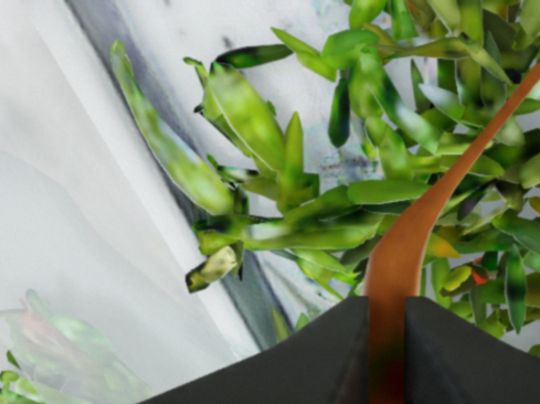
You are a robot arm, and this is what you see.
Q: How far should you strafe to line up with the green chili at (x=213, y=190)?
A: 5.2 centimetres to the left.
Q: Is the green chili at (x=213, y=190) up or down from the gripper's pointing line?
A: Down.
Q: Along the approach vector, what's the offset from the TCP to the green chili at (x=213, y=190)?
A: Around 13.4 centimetres.
